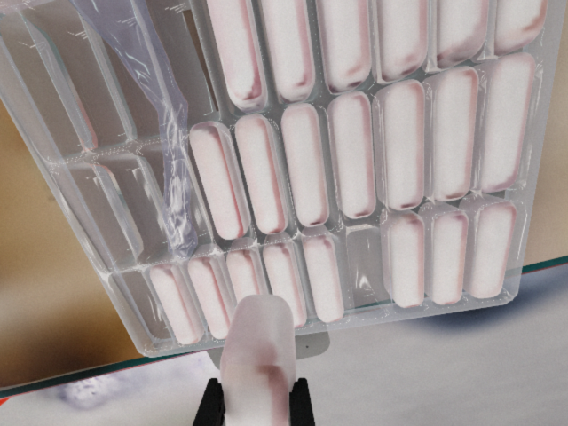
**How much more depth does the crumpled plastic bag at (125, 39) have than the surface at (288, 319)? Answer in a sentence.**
The range offset of the crumpled plastic bag at (125, 39) beyond the surface at (288, 319) is 52 millimeters.

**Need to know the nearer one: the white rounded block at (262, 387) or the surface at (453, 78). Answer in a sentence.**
Between the surface at (453, 78) and the white rounded block at (262, 387), the nearer to the camera turns out to be the white rounded block at (262, 387).

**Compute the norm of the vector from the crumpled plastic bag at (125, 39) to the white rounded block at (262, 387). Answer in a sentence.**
The distance of the crumpled plastic bag at (125, 39) from the white rounded block at (262, 387) is about 225 millimeters.

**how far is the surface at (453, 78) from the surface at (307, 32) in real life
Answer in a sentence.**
The estimated distance from the surface at (453, 78) to the surface at (307, 32) is 114 millimeters.

